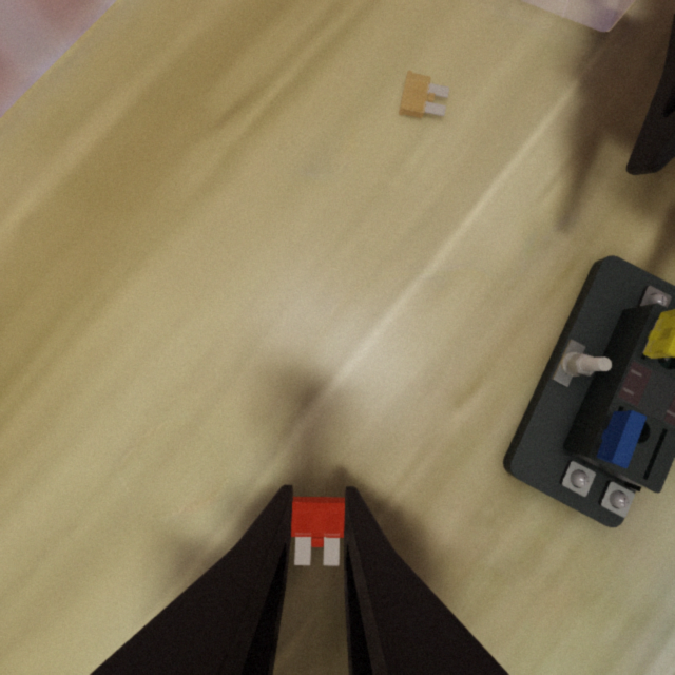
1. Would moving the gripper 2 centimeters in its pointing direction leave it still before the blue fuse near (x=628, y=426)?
No.
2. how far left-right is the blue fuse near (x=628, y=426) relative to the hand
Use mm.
It comes to 97 millimeters right.
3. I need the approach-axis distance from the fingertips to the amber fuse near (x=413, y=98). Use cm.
I'd say 8.5 centimeters.
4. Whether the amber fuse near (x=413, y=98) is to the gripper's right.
Yes.
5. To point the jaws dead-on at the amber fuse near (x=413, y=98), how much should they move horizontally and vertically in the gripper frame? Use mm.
Move 39 millimeters right and 133 millimeters up.
